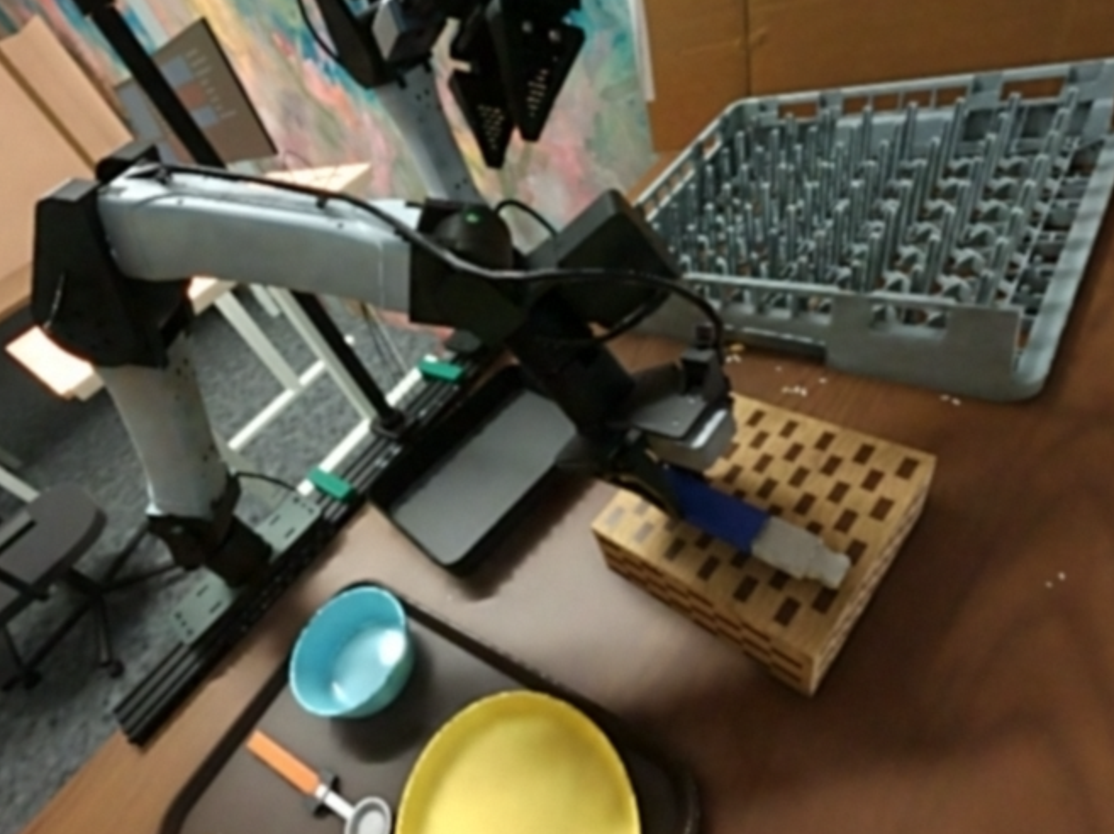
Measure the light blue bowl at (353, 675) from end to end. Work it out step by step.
Actual size ~ 11.9 cm
Opposite edges: (352, 592), (352, 717)
Size in pixels = 717 - 592 = 125 px
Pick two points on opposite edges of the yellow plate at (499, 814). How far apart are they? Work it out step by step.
Actual size ~ 18.2 cm
Opposite edges: (396, 832), (638, 832)
Size in pixels = 638 - 396 = 242 px
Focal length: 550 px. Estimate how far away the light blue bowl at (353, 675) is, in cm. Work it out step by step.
Distance = focal length * actual size / size in pixels = 550 * 11.9 / 125 = 52.4 cm
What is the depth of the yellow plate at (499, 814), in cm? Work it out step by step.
Distance = focal length * actual size / size in pixels = 550 * 18.2 / 242 = 41.4 cm
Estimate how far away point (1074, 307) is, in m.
0.553
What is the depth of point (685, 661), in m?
0.452
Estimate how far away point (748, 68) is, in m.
0.919
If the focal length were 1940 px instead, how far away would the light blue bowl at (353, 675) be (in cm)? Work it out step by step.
Distance = focal length * actual size / size in pixels = 1940 * 11.9 / 125 = 184.7 cm
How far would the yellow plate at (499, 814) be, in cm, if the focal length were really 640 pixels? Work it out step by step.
Distance = focal length * actual size / size in pixels = 640 * 18.2 / 242 = 48.1 cm
